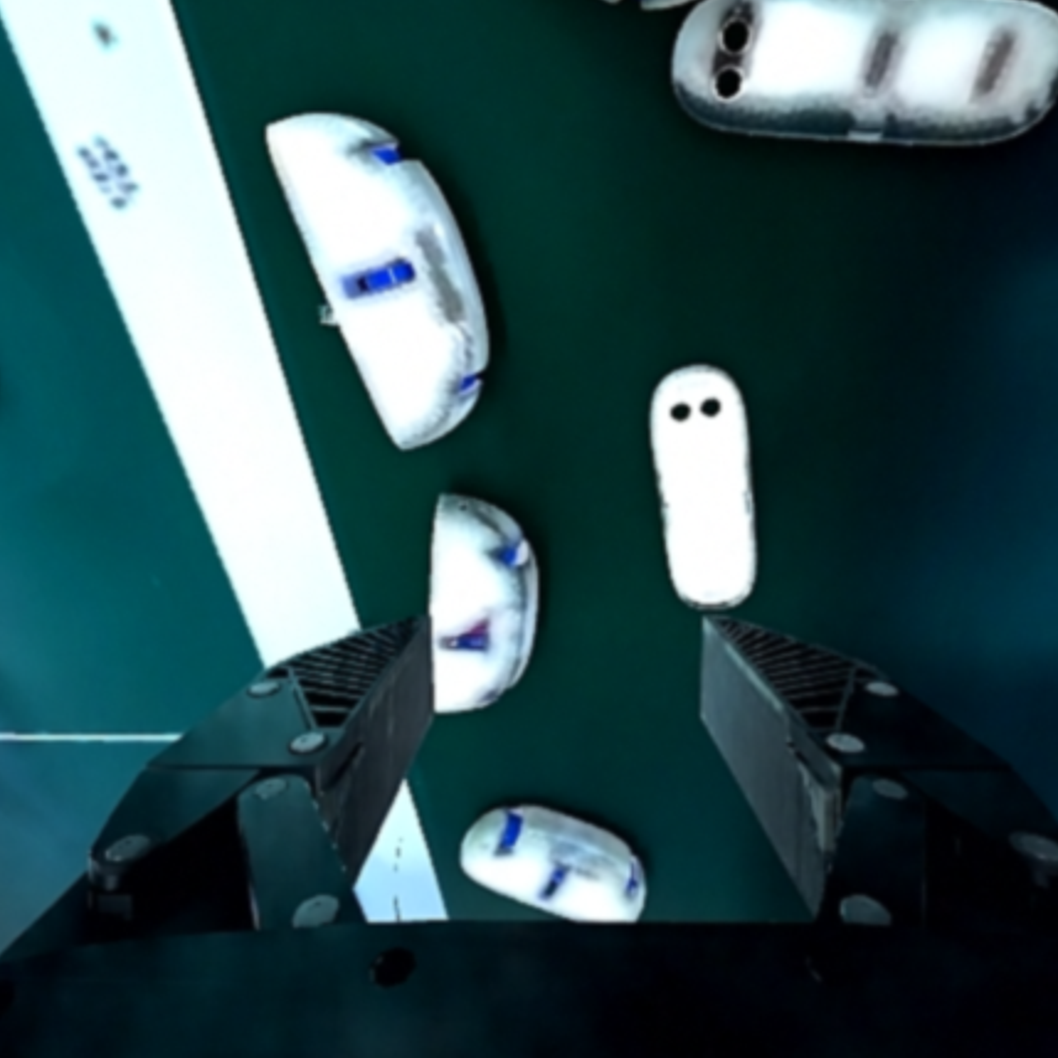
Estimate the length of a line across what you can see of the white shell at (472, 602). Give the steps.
Physical size ~ 3.9 cm
Opposite edges: (431, 602), (537, 602)
Apparent size = 537 - 431 = 106 px
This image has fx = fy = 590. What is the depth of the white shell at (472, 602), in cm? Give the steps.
Distance = focal length * physical size / apparent size = 590 * 3.9 / 106 = 21.7 cm
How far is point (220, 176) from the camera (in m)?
0.18
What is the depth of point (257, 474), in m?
0.23
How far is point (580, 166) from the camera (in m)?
0.17
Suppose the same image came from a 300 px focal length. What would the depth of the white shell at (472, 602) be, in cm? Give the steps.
Distance = focal length * physical size / apparent size = 300 * 3.9 / 106 = 11.0 cm
